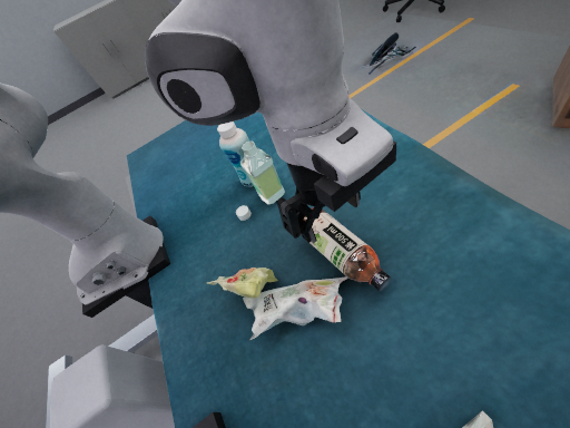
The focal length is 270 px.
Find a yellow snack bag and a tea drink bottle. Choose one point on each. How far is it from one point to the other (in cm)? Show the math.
Yellow snack bag: pixel (236, 283), depth ≈ 45.7 cm
Tea drink bottle: pixel (349, 261), depth ≈ 44.6 cm
Gap across the image ≈ 19.1 cm
Depth gap = 45.7 − 44.6 = 1.1 cm
Distance = √(gap across the image² + depth gap²) = √(19.1² + 1.1²) = 19.1 cm
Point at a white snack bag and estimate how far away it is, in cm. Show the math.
Location: (276, 308)
Edges: (253, 315), (341, 297)
Apparent size = √((341 − 253)² + (315 − 297)²) = 90 px
Actual size ≈ 14.5 cm
Depth = focal length × actual size / apparent size = 270 × 14.5 / 90 = 43.5 cm
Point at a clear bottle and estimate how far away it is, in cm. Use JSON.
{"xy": [267, 181], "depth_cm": 60.0}
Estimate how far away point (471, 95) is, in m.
1.758
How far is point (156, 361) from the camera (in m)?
0.641
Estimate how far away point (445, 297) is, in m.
0.429
